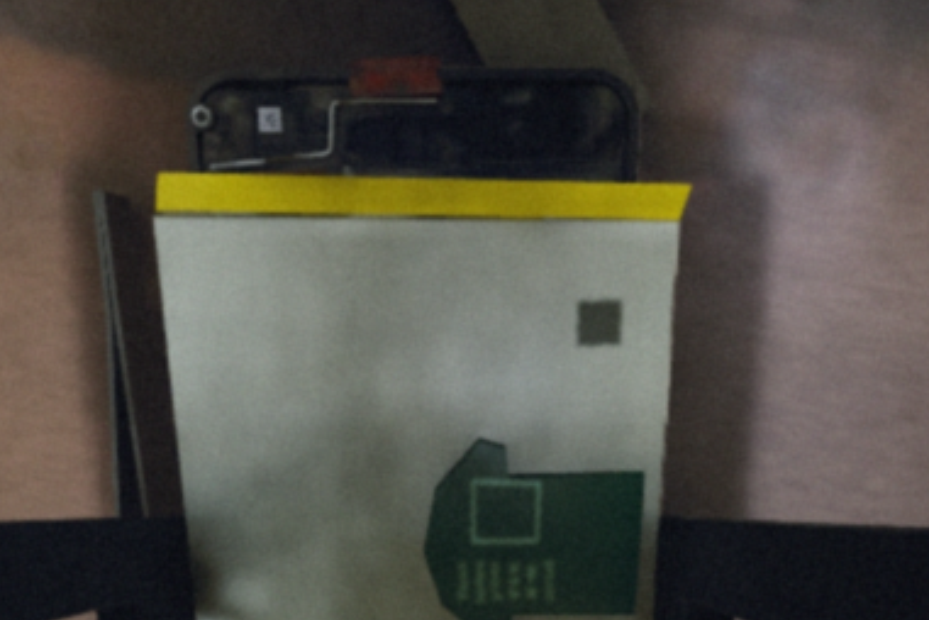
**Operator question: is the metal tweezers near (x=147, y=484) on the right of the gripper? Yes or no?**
No.

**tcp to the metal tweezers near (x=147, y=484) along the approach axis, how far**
1.6 centimeters.

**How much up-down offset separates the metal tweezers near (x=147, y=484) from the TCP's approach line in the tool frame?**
0.7 centimeters up.

